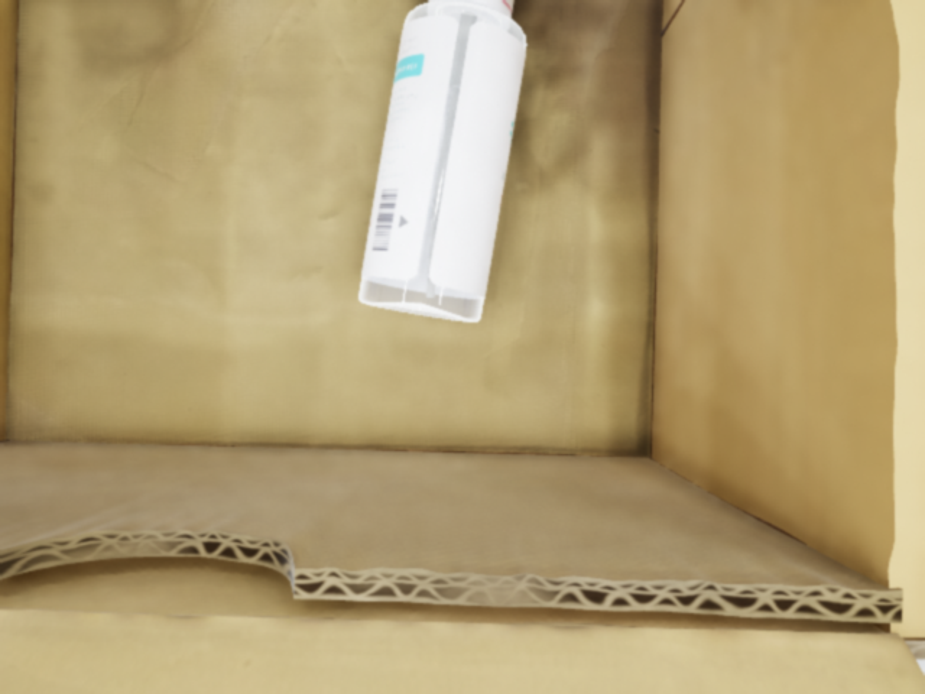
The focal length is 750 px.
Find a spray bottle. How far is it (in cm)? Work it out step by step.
Position in the image: (442, 164)
Endpoints: (383, 143), (507, 164)
Apparent size = √((507 - 383)² + (164 - 143)²) = 126 px
Real size ≈ 3.8 cm
Depth = focal length × real size / apparent size = 750 × 3.8 / 126 = 22.6 cm
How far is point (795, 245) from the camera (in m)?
0.146
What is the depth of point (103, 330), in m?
0.258
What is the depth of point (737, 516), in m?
0.164
